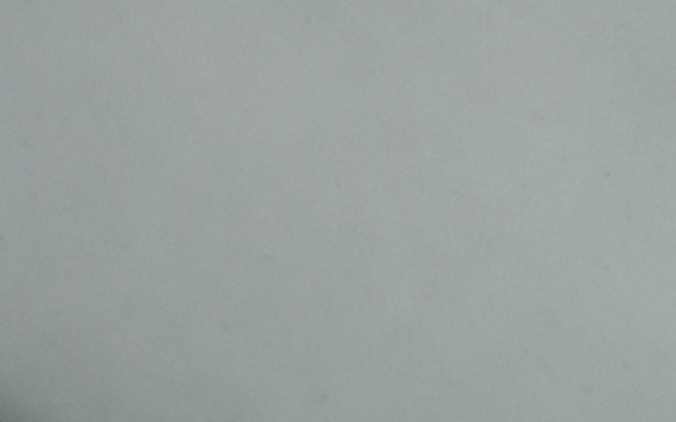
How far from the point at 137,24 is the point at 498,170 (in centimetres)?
12.4

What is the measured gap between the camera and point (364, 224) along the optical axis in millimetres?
322

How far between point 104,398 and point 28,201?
0.208 feet

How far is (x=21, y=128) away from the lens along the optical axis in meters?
0.312

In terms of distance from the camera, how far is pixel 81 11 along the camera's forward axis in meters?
0.323

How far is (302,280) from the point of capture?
1.032 ft

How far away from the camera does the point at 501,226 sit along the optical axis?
1.077 ft

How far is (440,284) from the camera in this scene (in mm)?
321

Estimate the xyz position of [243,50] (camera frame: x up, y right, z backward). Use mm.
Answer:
(51, -30, -329)

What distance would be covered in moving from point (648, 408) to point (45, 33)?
222 mm

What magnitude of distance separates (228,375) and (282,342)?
0.019 meters

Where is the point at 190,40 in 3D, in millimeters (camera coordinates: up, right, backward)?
(54, -47, -327)

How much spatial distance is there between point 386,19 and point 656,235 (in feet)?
0.371

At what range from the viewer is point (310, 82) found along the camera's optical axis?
0.330 meters

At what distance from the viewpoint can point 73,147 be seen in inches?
12.33

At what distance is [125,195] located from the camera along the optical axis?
312 mm

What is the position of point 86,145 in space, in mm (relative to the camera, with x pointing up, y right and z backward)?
(20, -77, -314)
